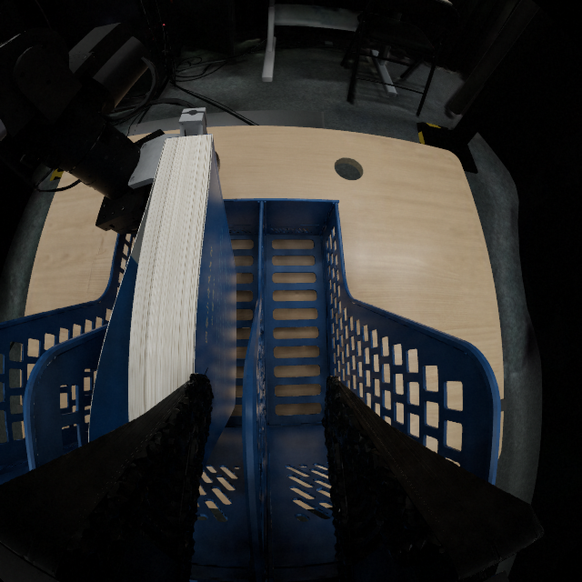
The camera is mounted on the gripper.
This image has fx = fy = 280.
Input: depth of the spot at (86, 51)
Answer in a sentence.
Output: The camera sees the spot at (86, 51) at a depth of 11.8 centimeters.
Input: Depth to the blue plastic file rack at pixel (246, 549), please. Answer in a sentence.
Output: In this image, the depth of the blue plastic file rack at pixel (246, 549) is roughly 7.9 centimeters.
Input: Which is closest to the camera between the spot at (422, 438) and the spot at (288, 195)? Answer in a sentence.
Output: The nearer to the camera, of the spot at (422, 438) and the spot at (288, 195), is the spot at (422, 438).
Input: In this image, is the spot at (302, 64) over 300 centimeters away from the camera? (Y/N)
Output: N
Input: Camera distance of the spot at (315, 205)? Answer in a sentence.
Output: The camera sees the spot at (315, 205) at a depth of 30.5 centimeters.
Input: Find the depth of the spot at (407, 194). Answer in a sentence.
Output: The spot at (407, 194) has a depth from the camera of 42.3 centimeters.
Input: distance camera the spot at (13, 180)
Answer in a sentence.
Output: The distance between the camera and the spot at (13, 180) comes out to 73.1 centimeters.
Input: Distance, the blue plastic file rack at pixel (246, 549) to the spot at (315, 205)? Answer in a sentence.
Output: In the real scene, the blue plastic file rack at pixel (246, 549) and the spot at (315, 205) are separated by 30.6 centimeters, point to point.
